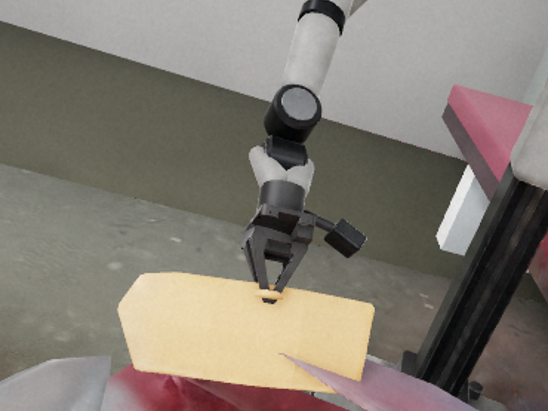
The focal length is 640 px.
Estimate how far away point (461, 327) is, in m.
1.28
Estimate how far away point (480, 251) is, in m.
1.21
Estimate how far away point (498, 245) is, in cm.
119.4
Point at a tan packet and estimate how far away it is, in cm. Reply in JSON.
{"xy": [168, 307], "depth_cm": 70.7}
